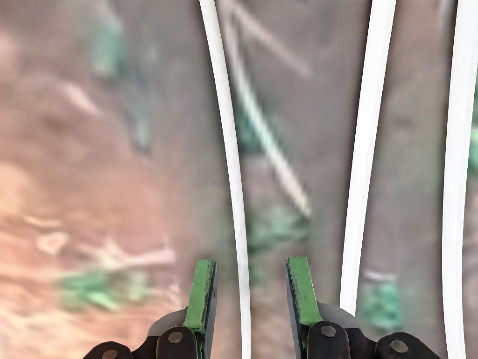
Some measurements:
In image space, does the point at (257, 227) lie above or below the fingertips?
above

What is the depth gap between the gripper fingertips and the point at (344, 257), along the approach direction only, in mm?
8 mm

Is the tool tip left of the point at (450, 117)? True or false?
true

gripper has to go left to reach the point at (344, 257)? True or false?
false

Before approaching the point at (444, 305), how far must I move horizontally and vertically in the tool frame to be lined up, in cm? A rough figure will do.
right: 9 cm and down: 2 cm

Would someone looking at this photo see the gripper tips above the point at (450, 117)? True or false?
false

